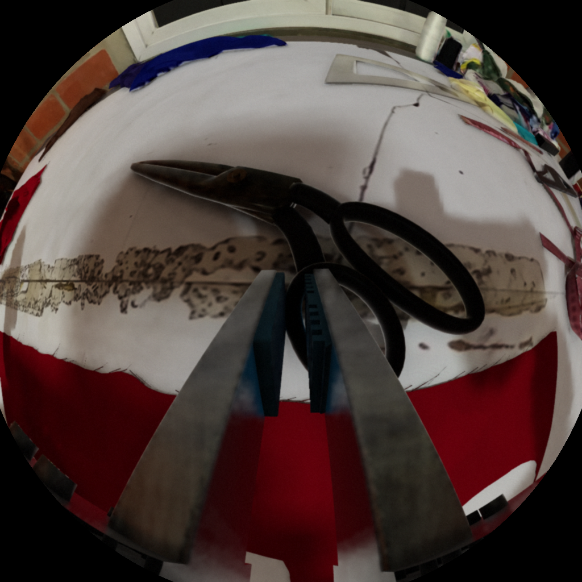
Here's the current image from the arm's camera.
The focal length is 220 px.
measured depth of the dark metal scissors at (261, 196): 9.6 cm.
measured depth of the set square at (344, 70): 17.0 cm.
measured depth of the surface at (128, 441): 8.8 cm.
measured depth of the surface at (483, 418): 8.0 cm.
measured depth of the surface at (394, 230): 9.0 cm.
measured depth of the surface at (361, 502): 1.2 cm.
